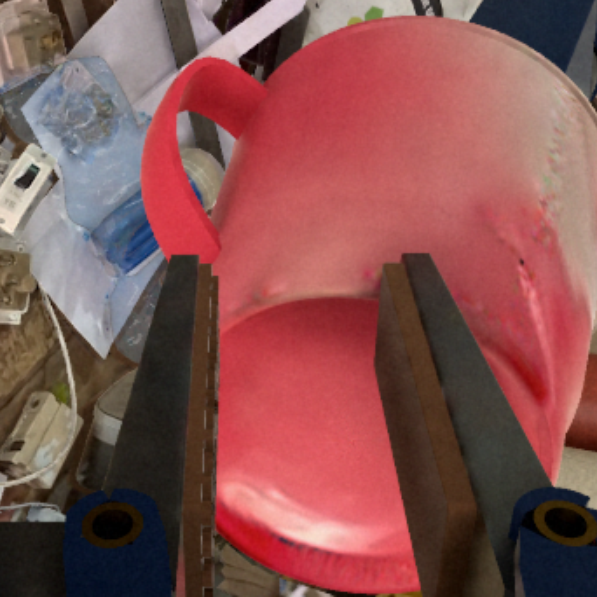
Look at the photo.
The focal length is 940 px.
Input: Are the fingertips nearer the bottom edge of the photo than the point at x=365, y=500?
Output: No.
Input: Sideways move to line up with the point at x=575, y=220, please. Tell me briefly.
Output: About 2 inches to the right, I think.
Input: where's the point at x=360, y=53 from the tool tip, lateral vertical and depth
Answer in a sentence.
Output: It needs 1 inch to the right, 1 inch up and 3 inches forward.
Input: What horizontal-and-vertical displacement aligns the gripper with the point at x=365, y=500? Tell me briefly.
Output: About 1 inch to the right and 2 inches down.
